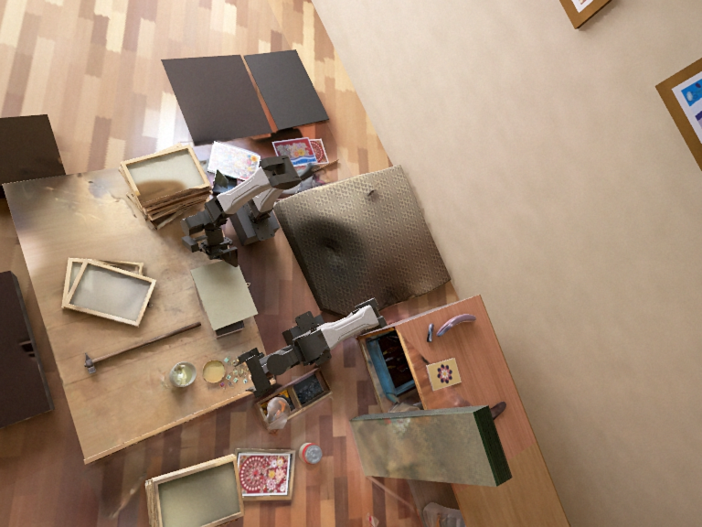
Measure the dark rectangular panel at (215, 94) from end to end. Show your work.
Real span ≈ 40.4 cm
Edge pixels: (201, 56), (233, 139)
Span in pixels = √((233 - 201)² + (139 - 56)²) = 89 px
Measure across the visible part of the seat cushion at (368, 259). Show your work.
Real span ≈ 59.7 cm
Edge pixels: (335, 182), (389, 306)
Span in pixels = √((389 - 335)² + (306 - 182)²) = 135 px
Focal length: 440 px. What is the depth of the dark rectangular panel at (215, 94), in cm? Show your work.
Distance from the camera = focal length × real span / span in pixels = 440 × 40.4 / 89 = 199.7 cm
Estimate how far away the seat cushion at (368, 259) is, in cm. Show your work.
Distance from the camera = focal length × real span / span in pixels = 440 × 59.7 / 135 = 194.6 cm
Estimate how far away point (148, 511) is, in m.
1.34
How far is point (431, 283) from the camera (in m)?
2.06
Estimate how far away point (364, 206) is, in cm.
197.7
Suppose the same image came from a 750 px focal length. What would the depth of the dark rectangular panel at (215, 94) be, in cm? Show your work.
Distance from the camera = focal length × real span / span in pixels = 750 × 40.4 / 89 = 340.4 cm
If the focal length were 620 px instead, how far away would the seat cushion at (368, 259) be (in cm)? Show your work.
Distance from the camera = focal length × real span / span in pixels = 620 × 59.7 / 135 = 274.2 cm
